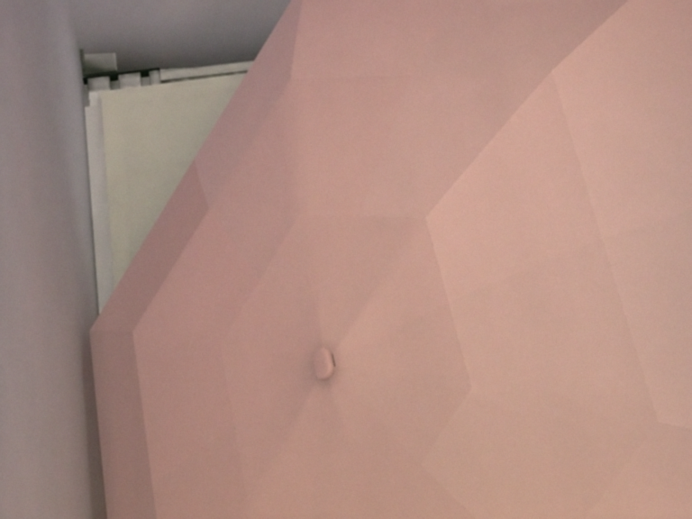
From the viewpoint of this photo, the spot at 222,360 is 1.132 m away.
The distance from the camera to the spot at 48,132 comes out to 1.291 m.
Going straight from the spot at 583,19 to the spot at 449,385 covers 0.242 m.
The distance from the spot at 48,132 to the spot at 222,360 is 0.272 m.
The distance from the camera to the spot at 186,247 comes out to 1.209 m.
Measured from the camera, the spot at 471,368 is 0.983 m away.
